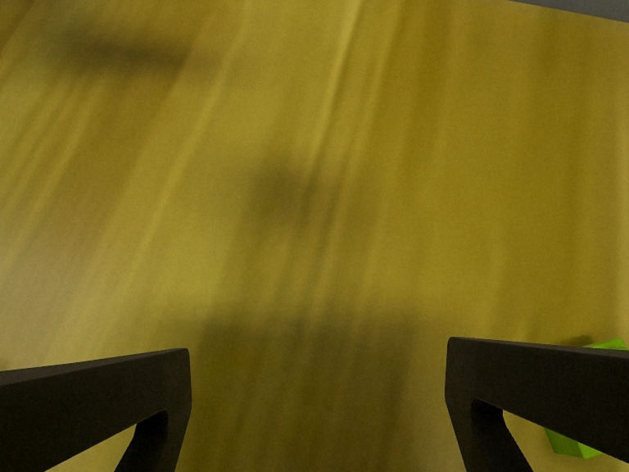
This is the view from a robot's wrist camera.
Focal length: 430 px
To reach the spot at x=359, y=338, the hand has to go right.
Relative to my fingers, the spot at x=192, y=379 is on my left.
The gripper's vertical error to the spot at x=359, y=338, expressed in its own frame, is 1in down.
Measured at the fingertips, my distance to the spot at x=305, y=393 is 3in.
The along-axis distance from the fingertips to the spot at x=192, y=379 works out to 3in.
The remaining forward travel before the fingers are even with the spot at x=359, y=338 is 3in.
